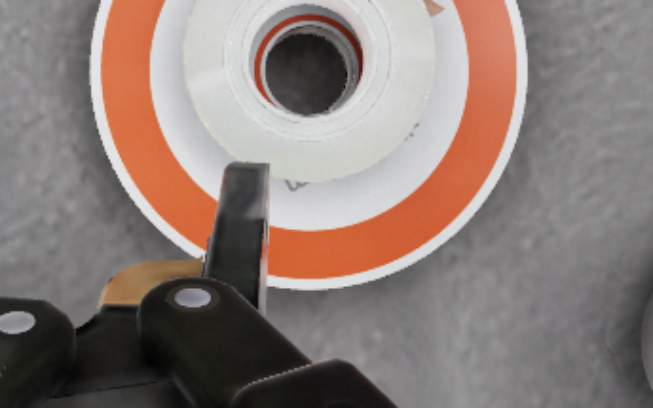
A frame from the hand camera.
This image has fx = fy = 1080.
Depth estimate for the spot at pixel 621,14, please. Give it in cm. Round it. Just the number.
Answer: 27
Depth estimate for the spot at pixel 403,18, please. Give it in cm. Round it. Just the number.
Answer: 22
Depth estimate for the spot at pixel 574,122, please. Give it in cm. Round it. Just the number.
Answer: 27
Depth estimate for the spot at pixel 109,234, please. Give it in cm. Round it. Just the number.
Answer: 27
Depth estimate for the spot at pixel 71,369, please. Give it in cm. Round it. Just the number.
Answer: 11
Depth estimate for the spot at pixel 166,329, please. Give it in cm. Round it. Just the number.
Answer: 11
